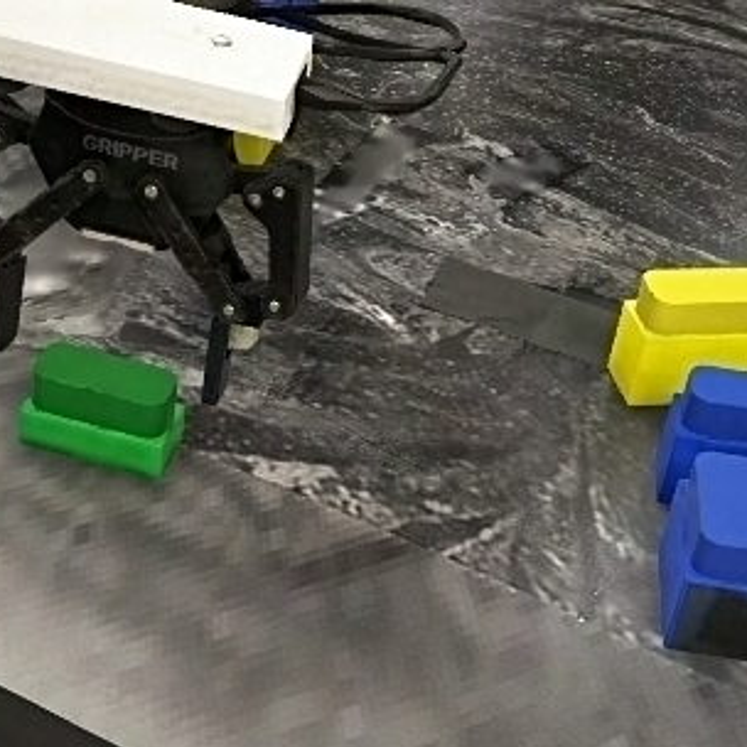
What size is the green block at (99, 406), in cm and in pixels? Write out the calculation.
True size ≈ 6.5 cm
Endpoints: (32, 389), (183, 429)
Size in the image = √((183 - 32)² + (429 - 389)²) = 156 px
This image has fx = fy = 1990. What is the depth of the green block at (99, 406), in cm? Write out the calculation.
Depth = focal length · true size / size in the image = 1990 · 6.5 / 156 = 82.9 cm
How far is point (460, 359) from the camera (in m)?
0.931
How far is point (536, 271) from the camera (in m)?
0.999
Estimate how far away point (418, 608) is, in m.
0.794
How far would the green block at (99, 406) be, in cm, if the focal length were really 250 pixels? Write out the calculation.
Depth = focal length · true size / size in the image = 250 · 6.5 / 156 = 10.4 cm
